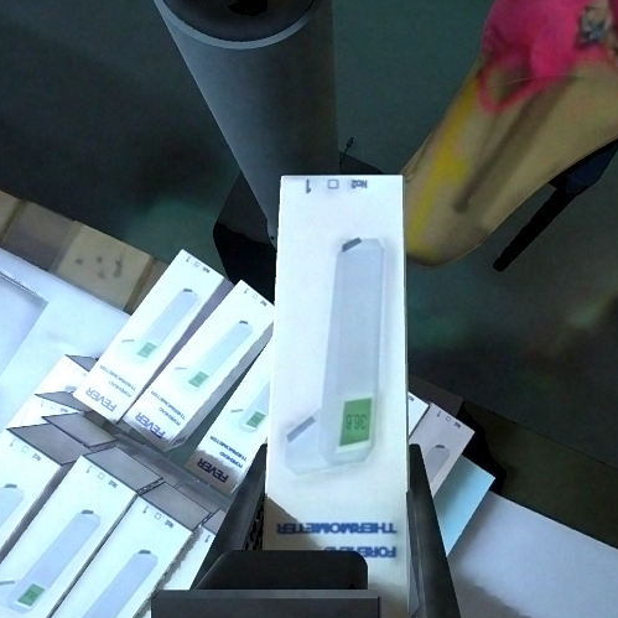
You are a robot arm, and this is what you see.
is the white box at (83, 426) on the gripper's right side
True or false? False
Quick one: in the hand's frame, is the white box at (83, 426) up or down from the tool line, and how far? Down: 3.7 in
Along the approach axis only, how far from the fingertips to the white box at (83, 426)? 7.0 in
